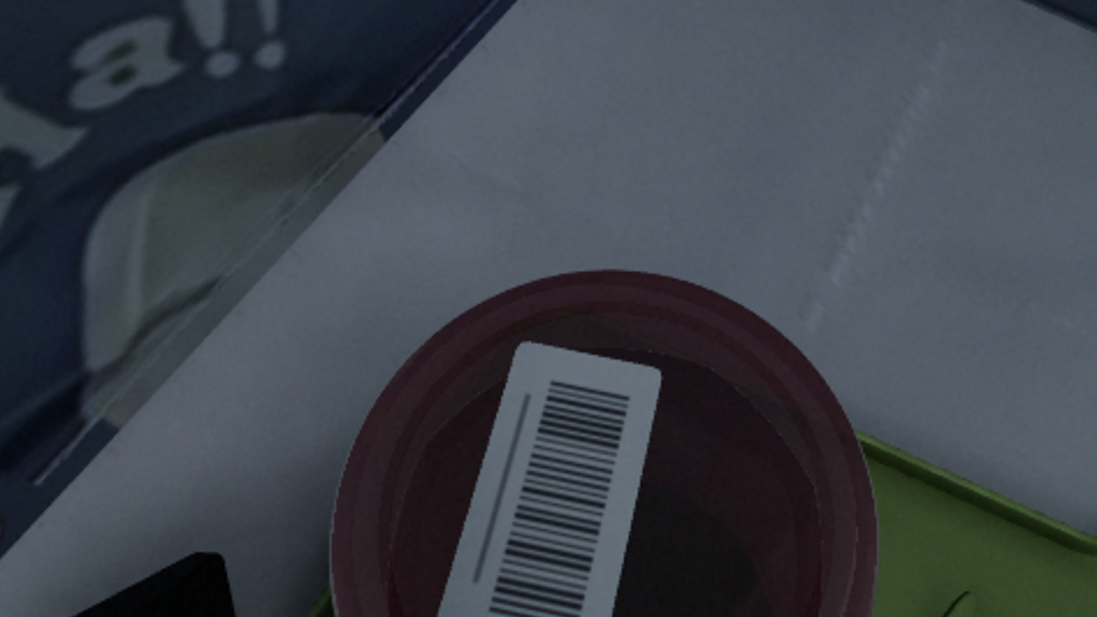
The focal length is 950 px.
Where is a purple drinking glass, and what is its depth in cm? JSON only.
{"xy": [522, 562], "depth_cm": 8.9}
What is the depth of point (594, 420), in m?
0.096
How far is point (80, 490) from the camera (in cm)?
21.5
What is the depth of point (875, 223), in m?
0.261
